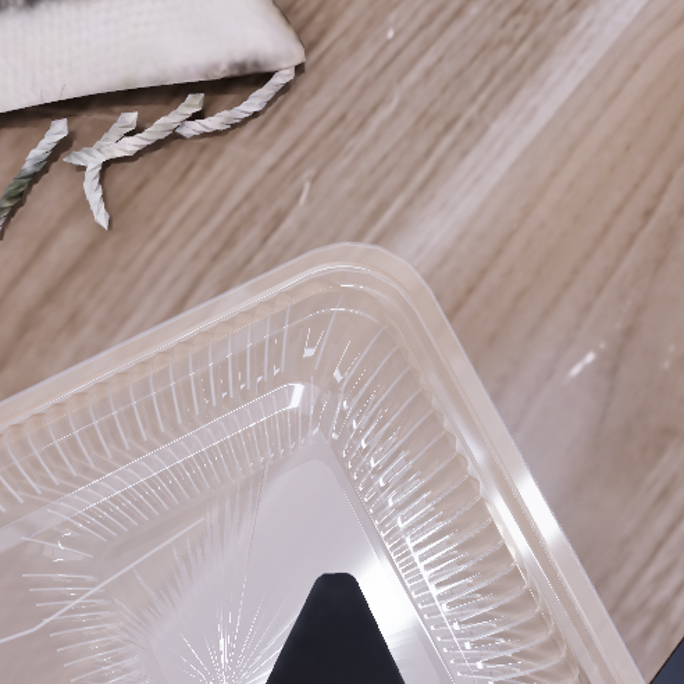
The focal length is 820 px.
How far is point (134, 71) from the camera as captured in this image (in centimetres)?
21.2

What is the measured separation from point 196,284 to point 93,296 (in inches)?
1.04

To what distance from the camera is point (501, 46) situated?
0.755 feet

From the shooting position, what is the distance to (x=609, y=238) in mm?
217

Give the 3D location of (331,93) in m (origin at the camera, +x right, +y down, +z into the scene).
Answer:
(-0.003, -0.066, 0.227)

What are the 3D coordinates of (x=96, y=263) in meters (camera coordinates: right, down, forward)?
(-0.063, -0.020, 0.217)

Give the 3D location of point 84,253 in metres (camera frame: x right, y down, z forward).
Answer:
(-0.066, -0.022, 0.217)

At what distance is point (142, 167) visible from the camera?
0.223m

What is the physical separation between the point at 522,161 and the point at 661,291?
5.0 cm

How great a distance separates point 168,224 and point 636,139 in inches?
4.97

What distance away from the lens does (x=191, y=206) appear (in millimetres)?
220

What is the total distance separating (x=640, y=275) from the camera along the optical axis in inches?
8.47

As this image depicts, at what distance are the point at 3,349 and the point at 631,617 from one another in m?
0.171

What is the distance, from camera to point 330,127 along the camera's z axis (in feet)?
0.738

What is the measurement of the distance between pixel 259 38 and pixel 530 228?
84mm

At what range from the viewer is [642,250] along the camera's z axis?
21.7cm

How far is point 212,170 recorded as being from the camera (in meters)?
0.222

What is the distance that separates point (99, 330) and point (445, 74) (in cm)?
11.4
